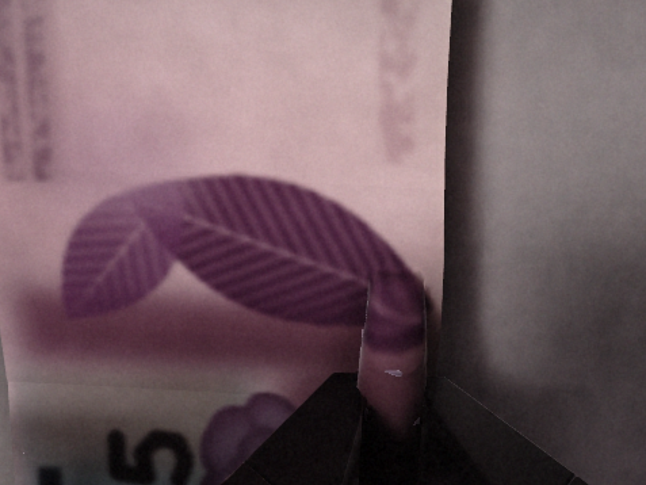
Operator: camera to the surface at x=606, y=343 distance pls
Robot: 125 mm
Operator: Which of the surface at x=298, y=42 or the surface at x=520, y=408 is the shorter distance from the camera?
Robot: the surface at x=298, y=42
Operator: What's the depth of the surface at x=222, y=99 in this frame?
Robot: 97 mm
